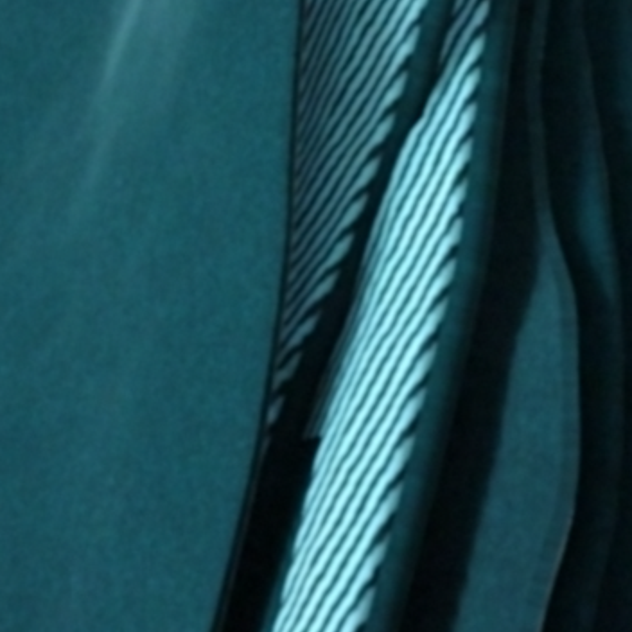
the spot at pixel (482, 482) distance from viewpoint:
13.0 cm.
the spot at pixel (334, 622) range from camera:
12.2 cm.
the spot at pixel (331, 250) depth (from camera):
14.4 cm.
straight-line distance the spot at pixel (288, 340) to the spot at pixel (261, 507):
1.8 cm.
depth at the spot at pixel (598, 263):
14.1 cm.
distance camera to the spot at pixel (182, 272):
14.8 cm.
